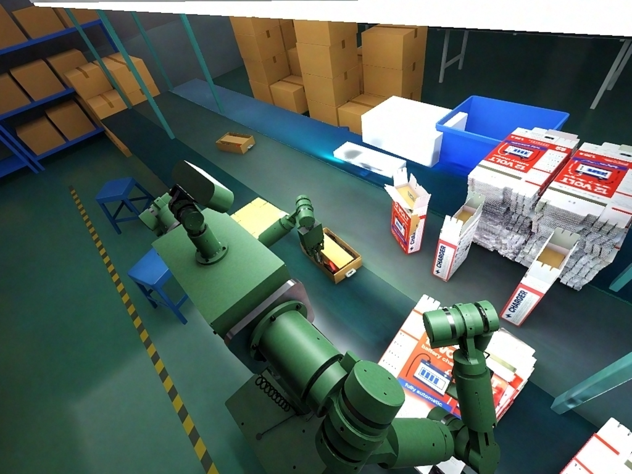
Operator: Say the depth of the product package at (399, 212).
Robot: 4.1 ft
Operator: What is the depth value of the surface at (212, 427)?
Robot: 5.6 ft
Operator: Say the depth of the surface at (394, 99).
Robot: 6.5 ft
Operator: Report the depth value at the surface at (619, 320).
Robot: 3.3 ft
Operator: Q: distance between the surface at (311, 428) and the surface at (212, 427)?
Robot: 2.4 ft
